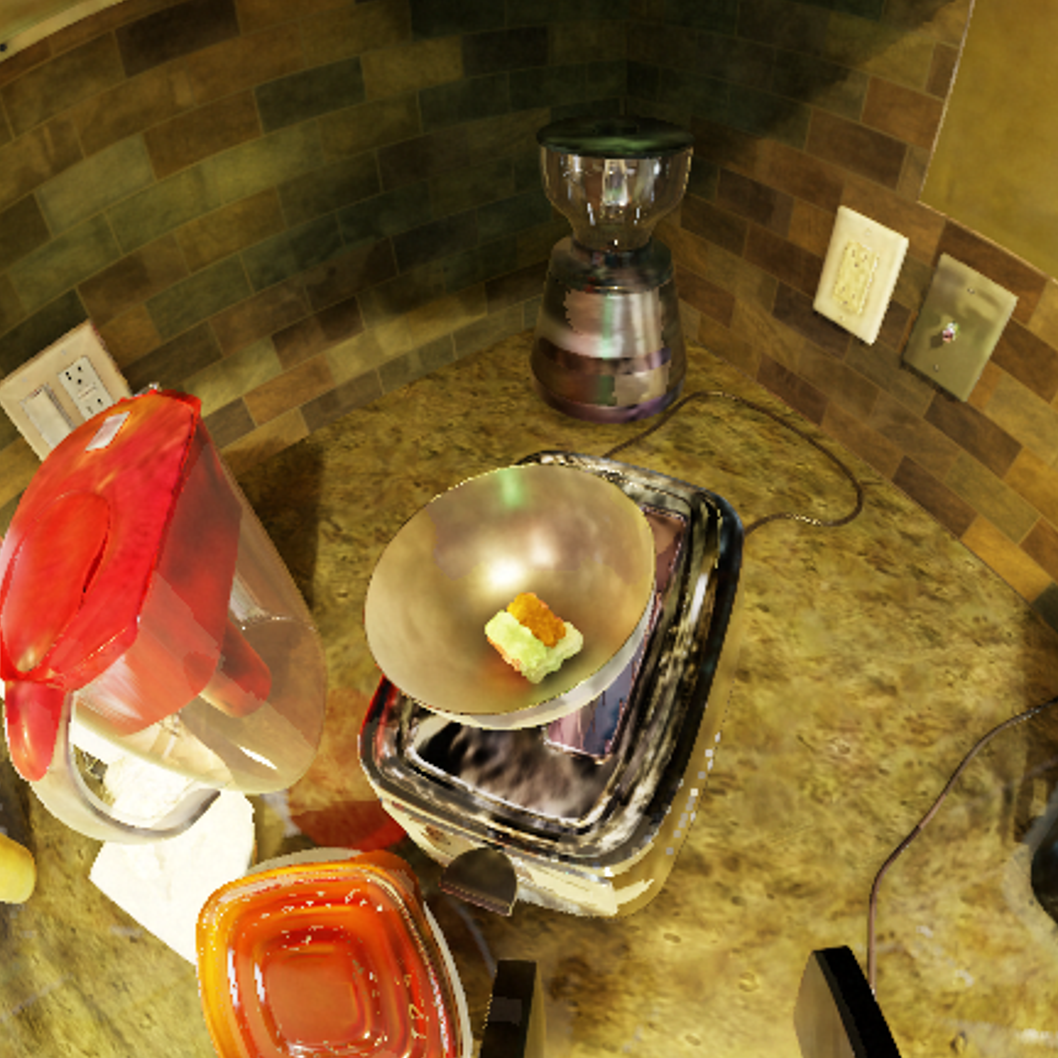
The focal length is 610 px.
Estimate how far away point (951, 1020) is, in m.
0.308
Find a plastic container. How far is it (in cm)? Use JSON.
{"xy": [319, 958], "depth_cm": 25.9}
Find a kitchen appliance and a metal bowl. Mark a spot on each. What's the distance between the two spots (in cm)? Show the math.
Kitchen appliance: pixel (630, 336), depth: about 56.7 cm
Metal bowl: pixel (557, 547), depth: about 29.3 cm
Gap in the image plane: about 21.5 cm
Depth gap = 56.7 - 29.3 = 27.4 cm
Distance = sqrt(gap in the image plane^2 + depth gap^2) = sqrt(21.5^2 + 27.4^2) = 34.8 cm
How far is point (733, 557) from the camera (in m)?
0.318
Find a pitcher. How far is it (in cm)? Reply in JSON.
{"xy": [233, 701], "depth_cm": 29.6}
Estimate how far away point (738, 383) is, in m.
0.690
